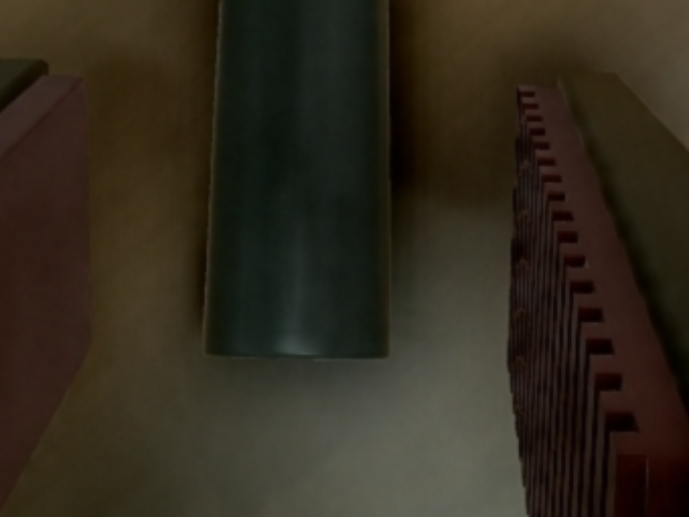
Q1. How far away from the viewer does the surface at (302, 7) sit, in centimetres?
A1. I'd estimate 15.3 cm.

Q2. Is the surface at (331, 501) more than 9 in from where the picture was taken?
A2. nope

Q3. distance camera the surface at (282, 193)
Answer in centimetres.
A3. 15.2 cm.

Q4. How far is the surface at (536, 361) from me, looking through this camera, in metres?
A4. About 0.102 m.

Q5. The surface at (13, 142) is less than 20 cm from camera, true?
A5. yep

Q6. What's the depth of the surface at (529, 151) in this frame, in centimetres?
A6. 11.3 cm, roughly.

